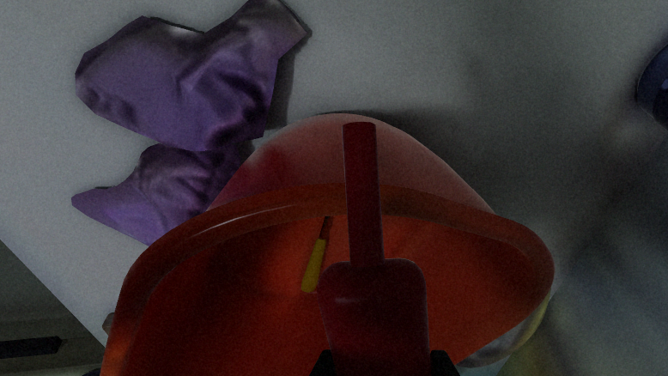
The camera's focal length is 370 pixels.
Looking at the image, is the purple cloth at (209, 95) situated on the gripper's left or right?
Left

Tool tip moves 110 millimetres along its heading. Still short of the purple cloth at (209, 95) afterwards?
Yes

